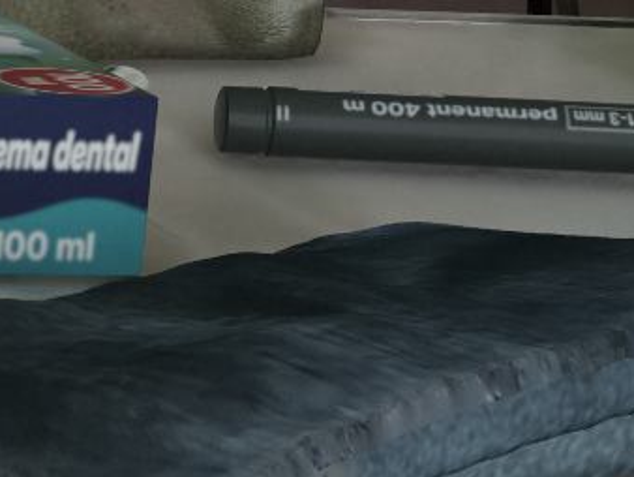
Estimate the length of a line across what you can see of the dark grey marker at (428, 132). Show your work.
Actual size ≈ 1.5 cm
Edges: (427, 164), (430, 94)
Size in pixels = √((430 - 427)² + (164 - 94)²) = 70 px
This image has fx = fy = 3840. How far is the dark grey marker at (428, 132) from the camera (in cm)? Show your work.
Distance = focal length · actual size / size in pixels = 3840 · 1.5 / 70 = 82.3 cm
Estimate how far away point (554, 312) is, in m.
0.545
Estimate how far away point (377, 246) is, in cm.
59.0
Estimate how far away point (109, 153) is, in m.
0.673
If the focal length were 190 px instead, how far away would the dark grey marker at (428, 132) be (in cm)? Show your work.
Distance = focal length · actual size / size in pixels = 190 · 1.5 / 70 = 4.1 cm
